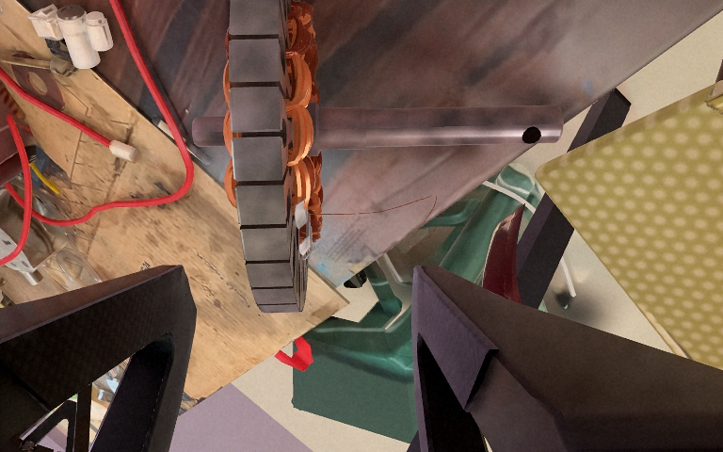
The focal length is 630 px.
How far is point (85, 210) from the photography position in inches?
19.04

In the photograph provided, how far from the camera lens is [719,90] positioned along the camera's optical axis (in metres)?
0.479

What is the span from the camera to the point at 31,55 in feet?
1.254

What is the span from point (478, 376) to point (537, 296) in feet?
2.344

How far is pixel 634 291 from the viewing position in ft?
2.098

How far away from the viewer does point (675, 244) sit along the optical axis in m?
0.581

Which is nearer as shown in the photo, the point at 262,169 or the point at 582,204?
the point at 262,169

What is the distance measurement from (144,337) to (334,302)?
0.294m

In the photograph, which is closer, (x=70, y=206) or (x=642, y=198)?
(x=70, y=206)

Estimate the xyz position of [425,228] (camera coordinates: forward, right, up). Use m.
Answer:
(1.256, 0.127, -0.005)

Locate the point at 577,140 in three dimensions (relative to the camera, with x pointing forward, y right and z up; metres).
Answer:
(0.962, 0.330, 0.130)

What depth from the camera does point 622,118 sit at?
100.1 cm

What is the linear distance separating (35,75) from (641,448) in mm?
433

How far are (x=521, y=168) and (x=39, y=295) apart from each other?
0.842 meters

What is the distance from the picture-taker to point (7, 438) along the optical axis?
6.1 cm

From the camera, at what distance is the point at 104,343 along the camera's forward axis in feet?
0.262

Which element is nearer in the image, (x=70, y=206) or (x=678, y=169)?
(x=70, y=206)

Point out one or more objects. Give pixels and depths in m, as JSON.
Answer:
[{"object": "red cable", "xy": [127, 32], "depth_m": 0.318}, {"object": "dark grey round armature", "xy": [278, 87], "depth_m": 0.159}, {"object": "white plastic fittings", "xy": [40, 19], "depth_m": 0.337}]
